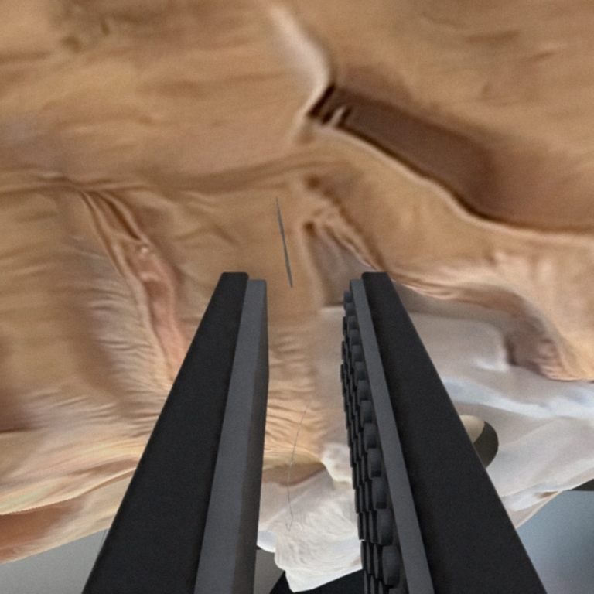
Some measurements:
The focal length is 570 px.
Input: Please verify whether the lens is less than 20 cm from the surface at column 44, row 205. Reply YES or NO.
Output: YES
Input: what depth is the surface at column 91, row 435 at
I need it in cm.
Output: 13.2 cm
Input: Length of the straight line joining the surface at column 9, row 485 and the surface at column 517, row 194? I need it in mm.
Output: 121 mm
